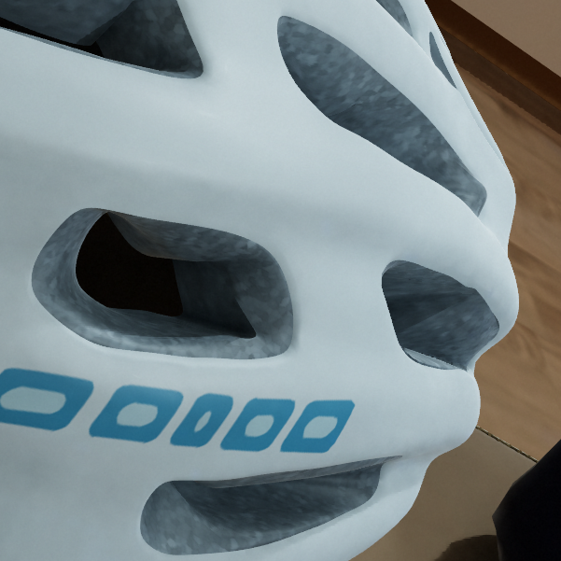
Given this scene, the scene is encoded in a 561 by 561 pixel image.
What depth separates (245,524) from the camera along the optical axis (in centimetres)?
42.1

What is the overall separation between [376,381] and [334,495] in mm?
39

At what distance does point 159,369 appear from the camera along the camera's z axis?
38.1 cm

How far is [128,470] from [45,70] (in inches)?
2.75

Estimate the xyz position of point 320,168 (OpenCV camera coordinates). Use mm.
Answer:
(7, -19, 394)

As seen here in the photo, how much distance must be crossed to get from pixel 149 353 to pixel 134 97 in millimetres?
43

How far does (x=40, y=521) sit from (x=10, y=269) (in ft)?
0.15

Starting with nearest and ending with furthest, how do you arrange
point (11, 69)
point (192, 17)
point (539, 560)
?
point (11, 69) < point (192, 17) < point (539, 560)

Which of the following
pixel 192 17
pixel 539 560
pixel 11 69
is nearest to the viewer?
pixel 11 69

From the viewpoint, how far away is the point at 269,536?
1.387ft

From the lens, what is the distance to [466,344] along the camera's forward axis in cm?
47.1

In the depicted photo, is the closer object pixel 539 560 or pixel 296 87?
pixel 296 87

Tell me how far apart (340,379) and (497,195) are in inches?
3.39

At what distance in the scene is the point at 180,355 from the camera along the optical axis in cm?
38.5

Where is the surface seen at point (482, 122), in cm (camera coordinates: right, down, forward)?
(4.3, -3.4, 49.1)

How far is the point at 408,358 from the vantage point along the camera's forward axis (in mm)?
429

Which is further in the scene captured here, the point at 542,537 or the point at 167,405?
the point at 542,537

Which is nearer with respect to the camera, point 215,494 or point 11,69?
point 11,69

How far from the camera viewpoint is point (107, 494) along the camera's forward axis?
1.276ft

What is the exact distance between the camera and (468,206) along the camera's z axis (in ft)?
1.47

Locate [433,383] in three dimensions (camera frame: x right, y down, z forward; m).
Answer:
(0.029, 0.020, 0.439)

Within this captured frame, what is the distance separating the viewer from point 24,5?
38.9 centimetres

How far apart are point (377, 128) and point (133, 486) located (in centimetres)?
9.4
